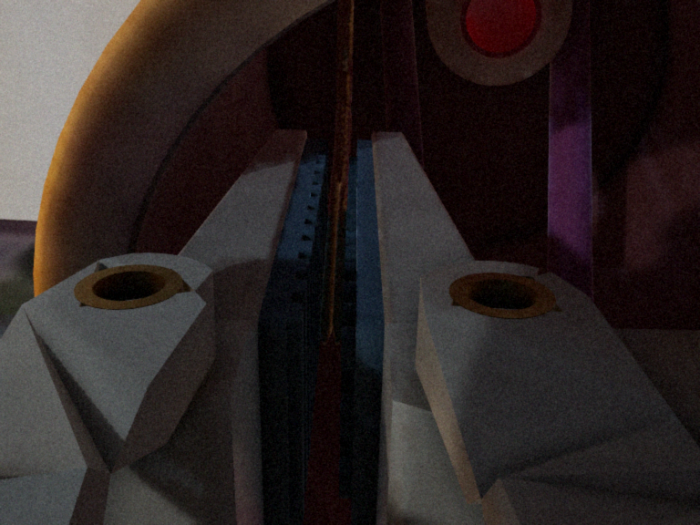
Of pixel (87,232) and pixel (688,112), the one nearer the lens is pixel (87,232).
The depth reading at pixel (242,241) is 6 cm.
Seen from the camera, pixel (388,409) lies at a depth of 4 cm.
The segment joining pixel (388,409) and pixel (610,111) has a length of 17 cm.
